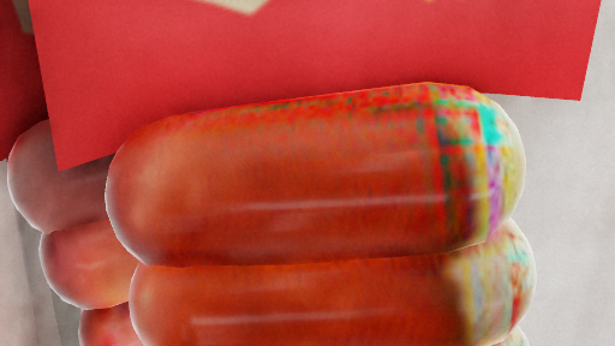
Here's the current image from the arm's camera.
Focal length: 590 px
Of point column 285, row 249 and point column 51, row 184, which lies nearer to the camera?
Point column 285, row 249, I think.
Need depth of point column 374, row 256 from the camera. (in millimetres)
It's 78 millimeters away.
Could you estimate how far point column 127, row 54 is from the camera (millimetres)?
Depth: 81 millimeters.
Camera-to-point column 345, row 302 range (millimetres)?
About 78 millimeters from the camera.
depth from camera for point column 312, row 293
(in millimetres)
The camera is 78 millimeters from point column 312, row 293.
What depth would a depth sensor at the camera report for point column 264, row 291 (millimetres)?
Looks like 78 millimeters.
